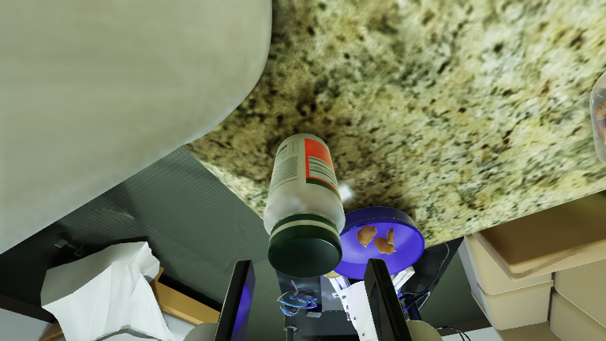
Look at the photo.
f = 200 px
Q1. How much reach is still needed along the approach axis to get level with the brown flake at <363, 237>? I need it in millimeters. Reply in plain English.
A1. The forward distance from the fingertips along the tool axis to the brown flake at <363, 237> is 85 millimeters.

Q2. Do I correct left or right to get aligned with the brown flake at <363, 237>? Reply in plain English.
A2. Relative to the gripper, the brown flake at <363, 237> is on the right.

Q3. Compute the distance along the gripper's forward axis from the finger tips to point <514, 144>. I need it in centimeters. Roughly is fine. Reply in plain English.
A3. Measured along the approach axis, the fingertips are short of point <514, 144> by 10 centimeters.

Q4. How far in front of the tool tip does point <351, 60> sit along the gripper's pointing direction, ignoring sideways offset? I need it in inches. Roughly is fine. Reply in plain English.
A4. In the pointing direction, the distance still to close between the jaws and point <351, 60> is 4 inches.

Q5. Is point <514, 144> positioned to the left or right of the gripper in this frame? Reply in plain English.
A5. Relative to the gripper, point <514, 144> is on the right.

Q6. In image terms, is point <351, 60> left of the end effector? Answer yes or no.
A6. No

